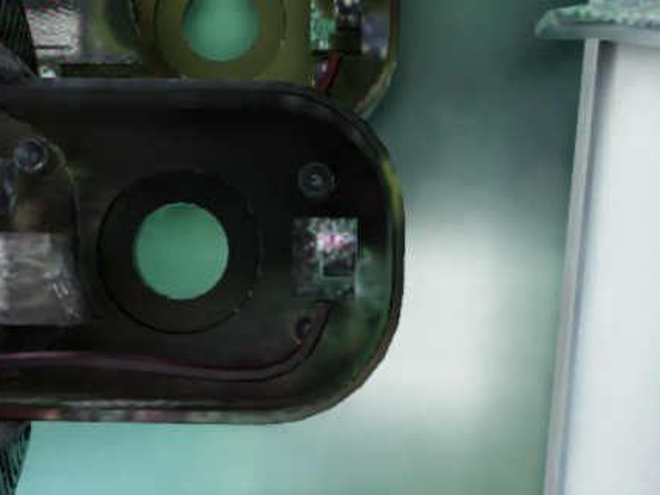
For this image, determine the depth of the black casing located at (291, 178). No need to be exact. Spell it out.
Nineteen centimetres.
Compare the depth of the surface at (428, 464) and the surface at (280, 105); which is closer to the camera?
The surface at (280, 105).
In three-dimensional space, how far apart are the black casing located at (291, 178) and the surface at (428, 464)? No need to be exact. Spell it out.
Ten centimetres.
Give the depth of the surface at (398, 347) relative to the camera. No need to be exact. Spell it out.
Twenty-four centimetres.
Need to know if the surface at (85, 435) is further from the camera than the surface at (336, 129).
Yes.
Roughly how far is the surface at (85, 435) from the surface at (425, 45) in the actual scene? No need to be exact. Spell it out.
Fifteen centimetres.
